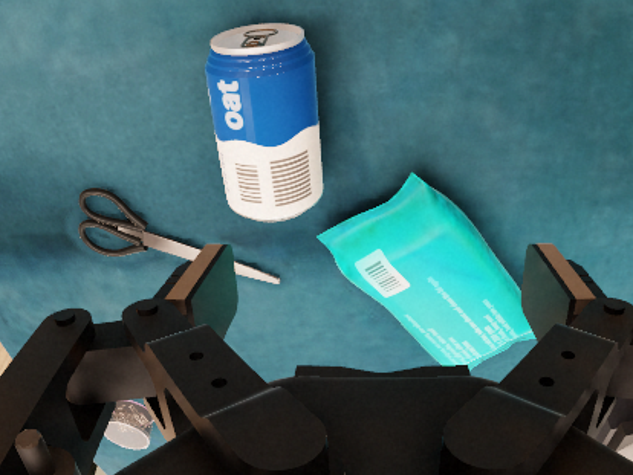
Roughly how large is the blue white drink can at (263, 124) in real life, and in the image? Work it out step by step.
Physical span ≈ 12.2 cm
Endpoints: (257, 24), (270, 221)
Apparent span = √((270 − 257)² + (221 − 24)²) = 197 px
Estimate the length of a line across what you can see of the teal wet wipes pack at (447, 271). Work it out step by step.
Physical span ≈ 9.2 cm
Endpoints: (391, 312), (486, 244)
Apparent span = √((486 − 391)² + (312 − 244)²) = 117 px
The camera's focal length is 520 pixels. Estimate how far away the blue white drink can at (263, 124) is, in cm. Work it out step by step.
Depth = focal length × physical span ÷ apparent span = 520 × 12.2 ÷ 197 = 32.2 cm
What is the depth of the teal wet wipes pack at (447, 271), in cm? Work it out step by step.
Depth = focal length × physical span ÷ apparent span = 520 × 9.2 ÷ 117 = 40.9 cm
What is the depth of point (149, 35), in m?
0.313
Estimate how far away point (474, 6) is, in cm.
30.7
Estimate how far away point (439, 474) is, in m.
0.063
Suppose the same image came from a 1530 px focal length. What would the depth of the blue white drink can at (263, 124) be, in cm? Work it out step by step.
Depth = focal length × physical span ÷ apparent span = 1530 × 12.2 ÷ 197 = 94.8 cm
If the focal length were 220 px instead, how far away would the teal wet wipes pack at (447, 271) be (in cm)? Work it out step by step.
Depth = focal length × physical span ÷ apparent span = 220 × 9.2 ÷ 117 = 17.3 cm
